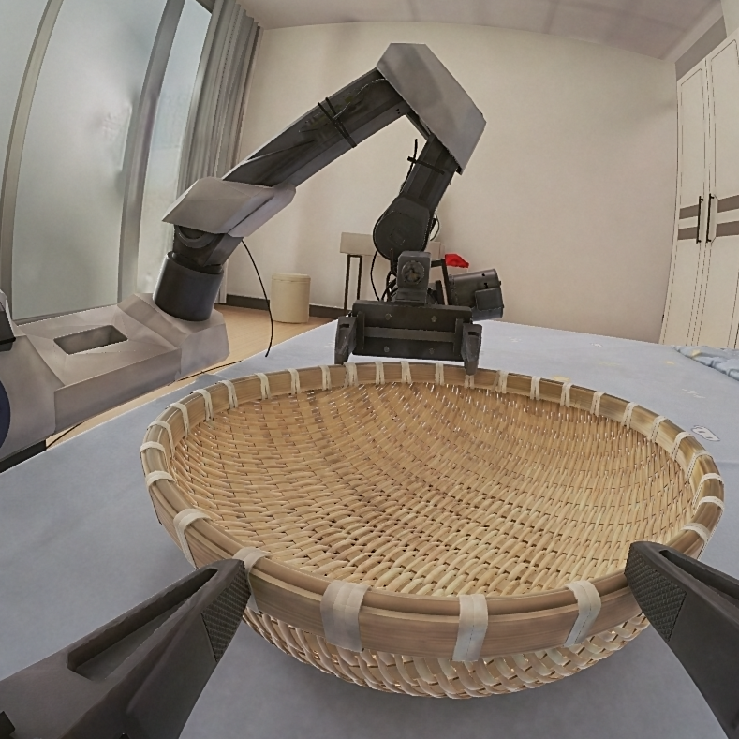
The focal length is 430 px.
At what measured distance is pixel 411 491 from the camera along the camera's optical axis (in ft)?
0.91

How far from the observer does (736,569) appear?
18.0cm

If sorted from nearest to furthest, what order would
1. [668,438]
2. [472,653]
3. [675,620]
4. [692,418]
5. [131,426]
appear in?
[675,620] → [472,653] → [668,438] → [131,426] → [692,418]

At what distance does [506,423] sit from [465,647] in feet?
0.83

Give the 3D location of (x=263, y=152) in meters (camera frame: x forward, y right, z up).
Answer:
(0.426, -0.123, 0.240)

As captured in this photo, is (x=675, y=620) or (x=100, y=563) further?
(x=100, y=563)

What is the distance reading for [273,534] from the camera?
0.686 ft

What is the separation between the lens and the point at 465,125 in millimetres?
380

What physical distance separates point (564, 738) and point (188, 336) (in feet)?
1.61

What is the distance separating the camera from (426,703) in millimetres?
130

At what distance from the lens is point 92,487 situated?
9.27 inches

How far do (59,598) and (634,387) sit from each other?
73.9 centimetres

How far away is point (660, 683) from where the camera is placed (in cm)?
12.0

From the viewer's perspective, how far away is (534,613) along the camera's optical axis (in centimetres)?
7.9

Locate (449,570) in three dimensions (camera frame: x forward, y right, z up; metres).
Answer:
(0.200, 0.039, -0.104)

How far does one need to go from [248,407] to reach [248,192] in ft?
0.91

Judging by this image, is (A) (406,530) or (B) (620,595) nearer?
(B) (620,595)
